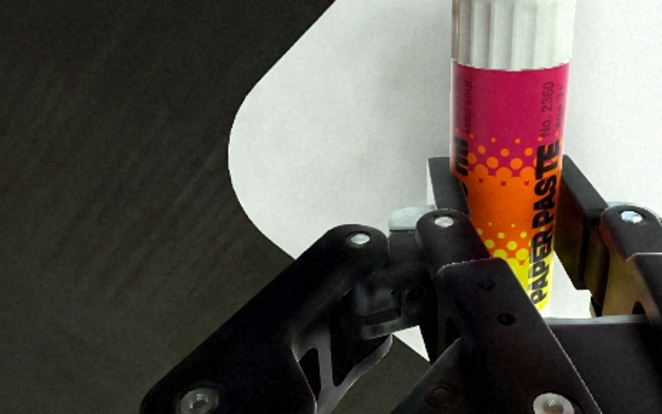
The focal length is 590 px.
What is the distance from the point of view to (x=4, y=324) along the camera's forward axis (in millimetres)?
1066

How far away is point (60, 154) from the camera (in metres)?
0.909

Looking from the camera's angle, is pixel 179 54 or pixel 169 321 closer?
pixel 179 54

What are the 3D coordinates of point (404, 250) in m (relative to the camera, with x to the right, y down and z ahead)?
(0.016, 0.009, 0.125)

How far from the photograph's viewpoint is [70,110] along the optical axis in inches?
34.46

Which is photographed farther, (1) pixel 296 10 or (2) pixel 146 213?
(2) pixel 146 213

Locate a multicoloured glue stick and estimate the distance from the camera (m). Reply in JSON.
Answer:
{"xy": [504, 70], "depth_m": 0.127}

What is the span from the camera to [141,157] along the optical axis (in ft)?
2.956

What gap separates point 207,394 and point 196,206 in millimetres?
868

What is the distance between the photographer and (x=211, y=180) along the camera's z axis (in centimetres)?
90.9

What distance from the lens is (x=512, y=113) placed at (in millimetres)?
131

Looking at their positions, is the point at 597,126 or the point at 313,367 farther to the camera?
the point at 597,126

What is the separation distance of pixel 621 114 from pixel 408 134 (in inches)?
2.73

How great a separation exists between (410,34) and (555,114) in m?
0.058

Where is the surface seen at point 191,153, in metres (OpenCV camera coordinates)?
(-0.203, -0.081, 0.891)

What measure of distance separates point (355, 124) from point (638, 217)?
0.311 feet

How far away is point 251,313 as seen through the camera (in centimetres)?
10.1

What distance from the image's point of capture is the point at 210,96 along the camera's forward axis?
2.779 ft
